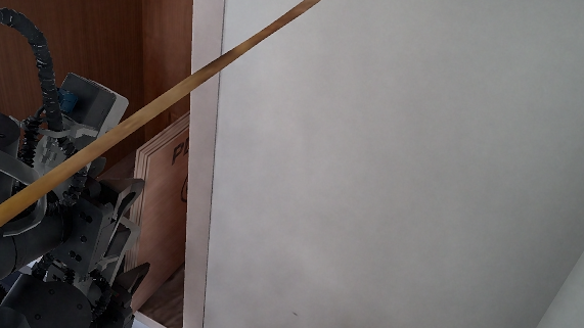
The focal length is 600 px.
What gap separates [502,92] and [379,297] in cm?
21.4

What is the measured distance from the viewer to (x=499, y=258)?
428 millimetres

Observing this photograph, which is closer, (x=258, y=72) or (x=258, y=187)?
(x=258, y=72)

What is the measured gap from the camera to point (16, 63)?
27.13 inches

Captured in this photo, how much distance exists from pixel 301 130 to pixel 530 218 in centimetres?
16.8

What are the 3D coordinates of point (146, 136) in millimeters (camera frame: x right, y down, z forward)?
(-248, -47, 1006)

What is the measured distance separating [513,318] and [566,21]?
0.226m

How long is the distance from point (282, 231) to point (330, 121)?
12.7 centimetres

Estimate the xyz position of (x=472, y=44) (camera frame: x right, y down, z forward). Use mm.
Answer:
(106, -71, 359)

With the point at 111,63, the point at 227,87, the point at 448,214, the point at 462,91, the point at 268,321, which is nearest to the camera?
the point at 462,91

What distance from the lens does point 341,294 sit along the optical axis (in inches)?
20.60

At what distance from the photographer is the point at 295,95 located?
43.6cm

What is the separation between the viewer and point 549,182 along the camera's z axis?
38.2cm

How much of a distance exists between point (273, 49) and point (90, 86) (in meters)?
0.132

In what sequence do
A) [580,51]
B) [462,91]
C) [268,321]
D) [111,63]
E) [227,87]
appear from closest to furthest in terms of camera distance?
1. [580,51]
2. [462,91]
3. [227,87]
4. [268,321]
5. [111,63]

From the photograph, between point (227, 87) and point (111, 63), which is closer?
point (227, 87)

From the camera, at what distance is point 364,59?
0.396 m

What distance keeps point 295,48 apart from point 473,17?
122 millimetres

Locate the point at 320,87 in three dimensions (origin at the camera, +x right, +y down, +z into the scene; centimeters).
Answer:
(2.0, -5.4, 42.3)

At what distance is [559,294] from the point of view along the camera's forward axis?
1.345ft

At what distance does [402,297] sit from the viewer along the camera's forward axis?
0.491 metres

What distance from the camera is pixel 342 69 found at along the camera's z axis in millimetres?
407

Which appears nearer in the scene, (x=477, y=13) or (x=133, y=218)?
(x=477, y=13)
